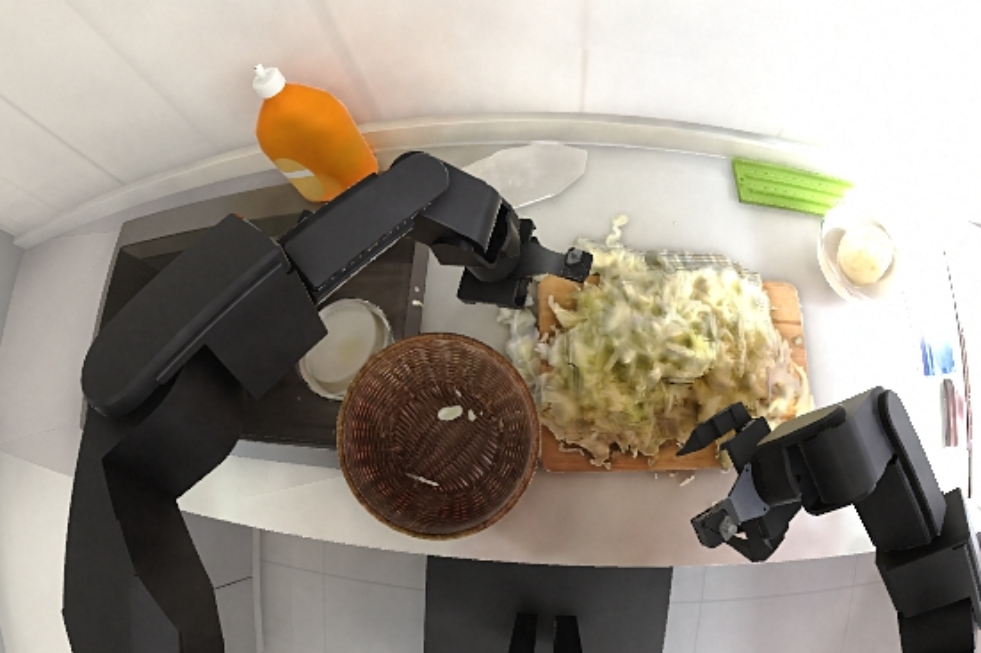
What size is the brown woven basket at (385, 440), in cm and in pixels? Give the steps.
True span ≈ 22.7 cm
Edge pixels: (438, 333), (438, 540)
Span in the image = 540 - 333 = 207 px
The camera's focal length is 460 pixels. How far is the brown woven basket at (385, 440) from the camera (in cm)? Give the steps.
Depth = focal length × true span / span in the image = 460 × 22.7 / 207 = 50.4 cm
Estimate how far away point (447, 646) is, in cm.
102.2
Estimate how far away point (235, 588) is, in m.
1.141
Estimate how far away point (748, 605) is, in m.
1.189
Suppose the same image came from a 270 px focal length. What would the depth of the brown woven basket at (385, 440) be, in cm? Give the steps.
Depth = focal length × true span / span in the image = 270 × 22.7 / 207 = 29.6 cm
